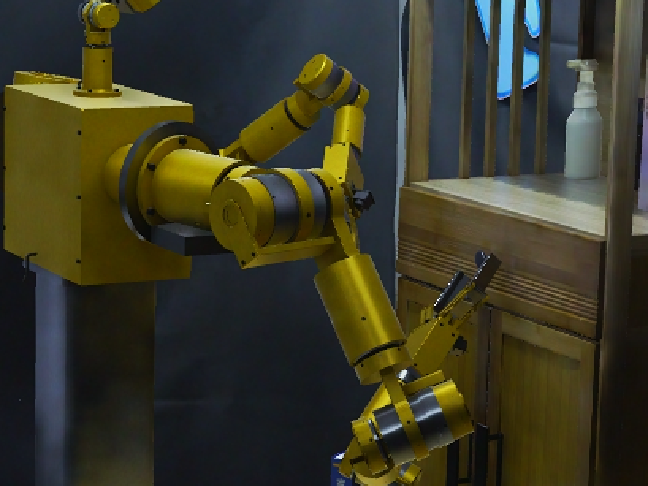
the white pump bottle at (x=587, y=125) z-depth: 3.7 m.
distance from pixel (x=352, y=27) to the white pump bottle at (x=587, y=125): 0.7 m.
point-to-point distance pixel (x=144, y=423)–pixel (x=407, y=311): 0.5 m.
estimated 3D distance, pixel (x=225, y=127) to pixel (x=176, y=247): 1.1 m.
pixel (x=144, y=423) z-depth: 3.4 m.
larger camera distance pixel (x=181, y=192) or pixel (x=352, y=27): Pixel (x=352, y=27).
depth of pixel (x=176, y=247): 3.1 m.
